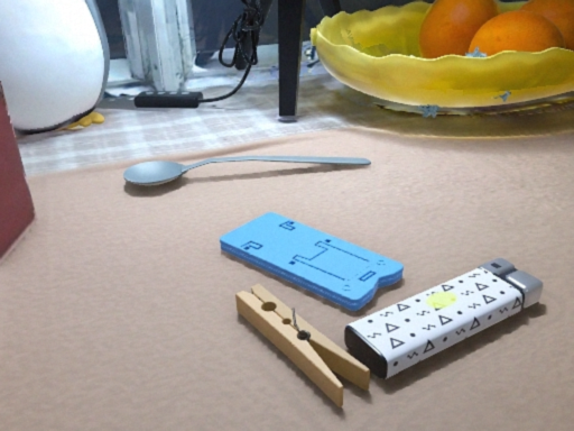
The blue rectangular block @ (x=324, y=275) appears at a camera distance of 24.0 centimetres.
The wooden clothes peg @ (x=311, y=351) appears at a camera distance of 19.4 centimetres.
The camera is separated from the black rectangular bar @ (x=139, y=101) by 47.5 centimetres.
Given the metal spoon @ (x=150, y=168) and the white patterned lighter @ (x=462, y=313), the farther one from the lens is the metal spoon.
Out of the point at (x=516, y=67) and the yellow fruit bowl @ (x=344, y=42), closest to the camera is the point at (x=516, y=67).
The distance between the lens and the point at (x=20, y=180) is 28.7 centimetres.
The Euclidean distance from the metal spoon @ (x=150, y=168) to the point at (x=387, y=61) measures 17.5 centimetres.
